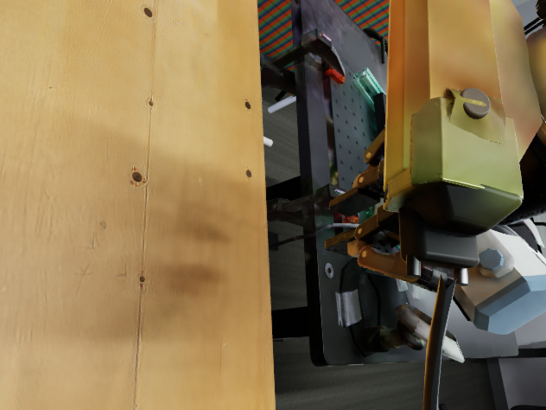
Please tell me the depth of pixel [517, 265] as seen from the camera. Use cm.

43.1

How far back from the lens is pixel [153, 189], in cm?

33.5

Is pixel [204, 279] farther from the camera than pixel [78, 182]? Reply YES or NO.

YES

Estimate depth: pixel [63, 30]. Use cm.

30.9

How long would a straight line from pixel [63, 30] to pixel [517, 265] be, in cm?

46.1

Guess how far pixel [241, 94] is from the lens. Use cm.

45.3

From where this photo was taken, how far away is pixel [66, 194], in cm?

28.1

